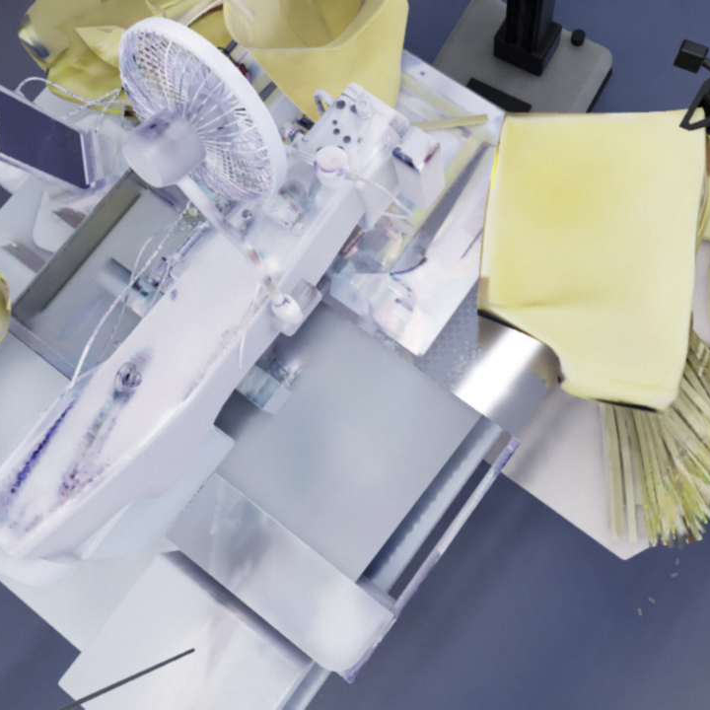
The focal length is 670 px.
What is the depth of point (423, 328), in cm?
110.4
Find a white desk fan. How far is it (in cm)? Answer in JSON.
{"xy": [188, 137], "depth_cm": 65.9}
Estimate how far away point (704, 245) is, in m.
1.465
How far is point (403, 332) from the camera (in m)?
1.104
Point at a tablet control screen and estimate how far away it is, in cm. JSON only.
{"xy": [19, 143], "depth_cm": 113.6}
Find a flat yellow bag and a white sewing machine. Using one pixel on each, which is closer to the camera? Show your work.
Flat yellow bag: at (621, 220), depth ≈ 99.2 cm
White sewing machine: at (123, 418), depth ≈ 80.9 cm
Depths: 80.9 < 99.2
Answer: white sewing machine
